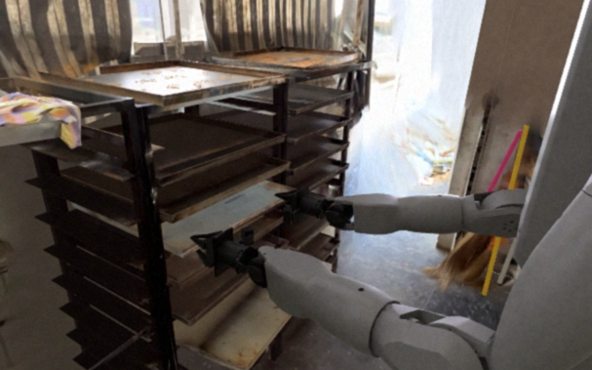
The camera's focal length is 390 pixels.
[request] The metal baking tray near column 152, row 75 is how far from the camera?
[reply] roughly 112.7 centimeters
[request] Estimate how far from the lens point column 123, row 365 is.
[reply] roughly 110.5 centimeters
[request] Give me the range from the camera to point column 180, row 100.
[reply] roughly 80.7 centimeters
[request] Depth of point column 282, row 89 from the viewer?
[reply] roughly 117.3 centimeters
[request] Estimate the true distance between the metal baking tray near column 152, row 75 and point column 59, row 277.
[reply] roughly 63.9 centimeters
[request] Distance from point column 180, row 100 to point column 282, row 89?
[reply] roughly 43.1 centimeters
